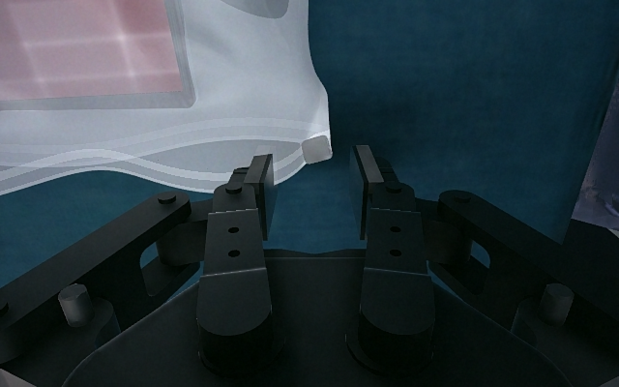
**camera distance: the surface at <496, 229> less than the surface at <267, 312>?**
no

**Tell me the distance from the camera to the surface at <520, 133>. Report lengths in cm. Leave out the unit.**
17.1

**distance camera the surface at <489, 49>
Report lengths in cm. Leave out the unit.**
15.4

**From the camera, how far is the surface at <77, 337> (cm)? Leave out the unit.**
7.7

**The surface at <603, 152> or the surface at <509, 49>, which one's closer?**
surface at <509, 49>

